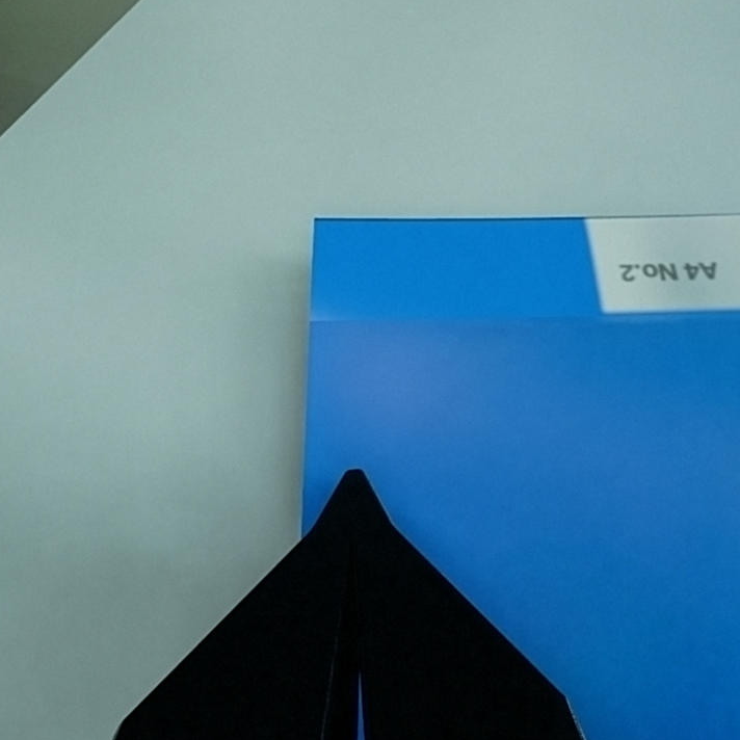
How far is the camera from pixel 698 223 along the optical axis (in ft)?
0.495

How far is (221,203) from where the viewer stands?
0.192 metres

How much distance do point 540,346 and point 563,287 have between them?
0.023 meters

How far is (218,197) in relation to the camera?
7.60 inches

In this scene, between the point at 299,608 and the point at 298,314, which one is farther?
the point at 298,314

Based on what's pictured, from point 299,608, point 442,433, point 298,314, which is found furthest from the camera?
point 298,314

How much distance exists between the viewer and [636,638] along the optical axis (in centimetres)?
11.7

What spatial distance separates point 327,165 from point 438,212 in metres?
0.055

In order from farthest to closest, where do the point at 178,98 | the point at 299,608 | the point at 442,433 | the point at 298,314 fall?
the point at 178,98
the point at 298,314
the point at 442,433
the point at 299,608

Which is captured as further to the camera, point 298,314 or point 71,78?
point 71,78

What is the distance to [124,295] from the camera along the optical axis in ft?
0.571

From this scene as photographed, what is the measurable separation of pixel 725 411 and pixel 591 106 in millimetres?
169

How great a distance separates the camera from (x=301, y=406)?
159 millimetres

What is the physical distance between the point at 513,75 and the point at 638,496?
0.214 m

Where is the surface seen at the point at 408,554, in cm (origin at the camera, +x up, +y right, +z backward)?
(-2.9, 0.6, -6.9)

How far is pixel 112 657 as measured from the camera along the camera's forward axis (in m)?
0.130

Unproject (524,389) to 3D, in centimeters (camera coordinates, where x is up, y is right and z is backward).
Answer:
(-0.6, 4.7, -13.3)

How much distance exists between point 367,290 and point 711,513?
0.120 meters

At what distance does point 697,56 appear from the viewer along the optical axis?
0.775ft

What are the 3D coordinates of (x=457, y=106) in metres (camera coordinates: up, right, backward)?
(0.130, 0.043, -0.217)

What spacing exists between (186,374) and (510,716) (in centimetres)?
14.9

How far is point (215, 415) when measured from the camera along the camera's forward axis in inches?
6.19
